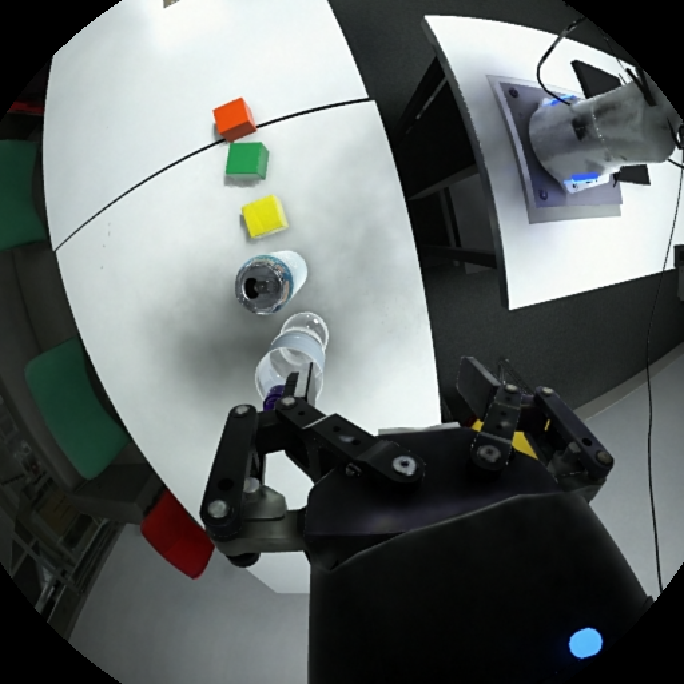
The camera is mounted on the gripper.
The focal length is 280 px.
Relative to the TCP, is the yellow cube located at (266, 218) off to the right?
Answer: no
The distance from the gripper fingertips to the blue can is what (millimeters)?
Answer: 172
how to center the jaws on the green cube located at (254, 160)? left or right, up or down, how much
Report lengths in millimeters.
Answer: 145 left and 194 up
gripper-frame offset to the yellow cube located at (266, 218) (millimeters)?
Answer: 127 left, 106 up and 243 forward
